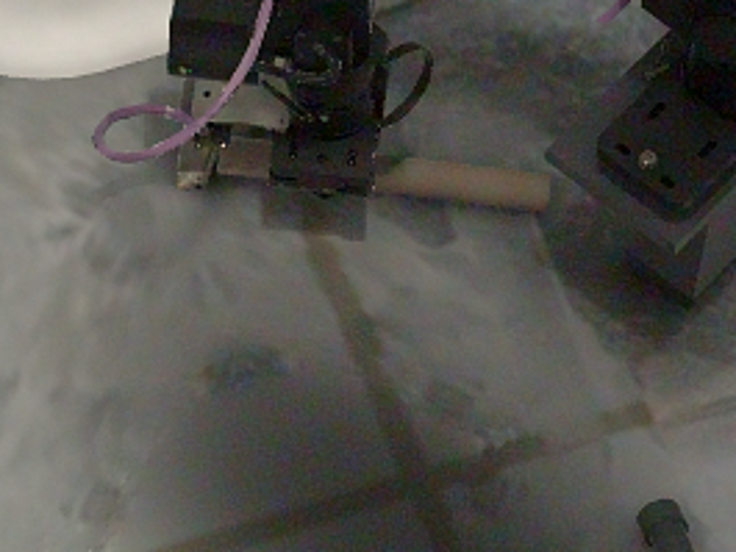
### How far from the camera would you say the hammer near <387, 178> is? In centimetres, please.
278 cm

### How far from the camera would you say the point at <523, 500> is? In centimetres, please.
269 cm

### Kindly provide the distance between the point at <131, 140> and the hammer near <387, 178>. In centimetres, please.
18 cm

